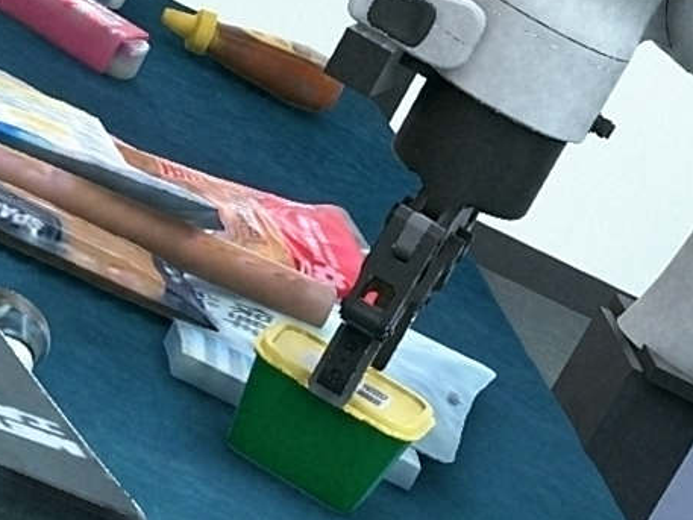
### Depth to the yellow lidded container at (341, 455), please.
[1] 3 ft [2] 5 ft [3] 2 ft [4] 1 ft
2

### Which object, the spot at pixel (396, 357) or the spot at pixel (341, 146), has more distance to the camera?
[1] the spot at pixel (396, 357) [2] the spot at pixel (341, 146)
2

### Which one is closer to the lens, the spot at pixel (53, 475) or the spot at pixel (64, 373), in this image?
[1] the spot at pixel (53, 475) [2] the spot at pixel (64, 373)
1

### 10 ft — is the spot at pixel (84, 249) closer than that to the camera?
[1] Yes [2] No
1

